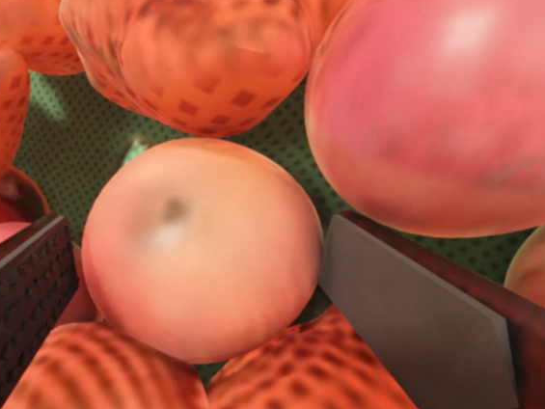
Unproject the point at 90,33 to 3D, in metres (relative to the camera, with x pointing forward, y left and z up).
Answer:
(0.085, 0.059, 0.054)

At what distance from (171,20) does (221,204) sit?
0.047 metres

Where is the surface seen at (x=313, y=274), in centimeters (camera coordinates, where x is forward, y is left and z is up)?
(9.4, -1.0, -2.2)

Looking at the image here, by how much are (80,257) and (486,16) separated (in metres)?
0.135

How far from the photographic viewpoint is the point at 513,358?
5.0cm

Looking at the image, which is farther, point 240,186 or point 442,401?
point 240,186

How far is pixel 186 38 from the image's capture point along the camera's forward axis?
7.2 centimetres

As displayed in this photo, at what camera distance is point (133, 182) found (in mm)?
79

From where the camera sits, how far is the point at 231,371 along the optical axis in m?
0.086

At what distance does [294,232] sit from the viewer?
0.086m

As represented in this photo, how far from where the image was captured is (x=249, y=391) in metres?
0.076

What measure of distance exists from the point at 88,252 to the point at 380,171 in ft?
0.263

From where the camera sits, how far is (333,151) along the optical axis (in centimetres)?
8.5

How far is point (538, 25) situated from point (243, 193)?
0.181 ft

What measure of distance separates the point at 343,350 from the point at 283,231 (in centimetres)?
4.1

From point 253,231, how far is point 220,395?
50 mm

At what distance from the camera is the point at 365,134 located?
7.5 centimetres

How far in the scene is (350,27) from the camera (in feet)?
0.257

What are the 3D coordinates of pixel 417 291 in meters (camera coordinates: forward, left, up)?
(0.063, -0.024, -0.017)
